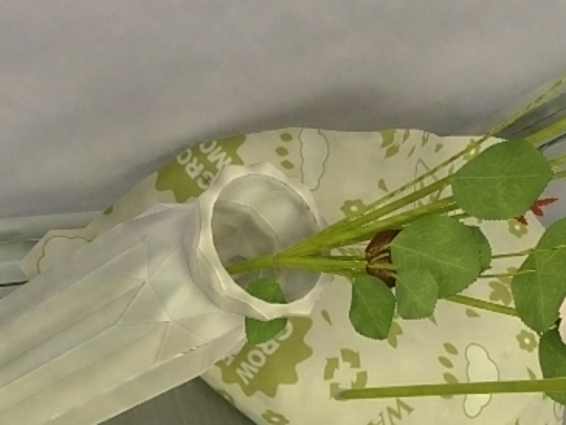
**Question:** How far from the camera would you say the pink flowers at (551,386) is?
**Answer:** About 55.7 cm.

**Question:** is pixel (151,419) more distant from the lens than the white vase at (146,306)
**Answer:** Yep.

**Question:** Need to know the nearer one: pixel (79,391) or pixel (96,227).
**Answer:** Pixel (79,391).

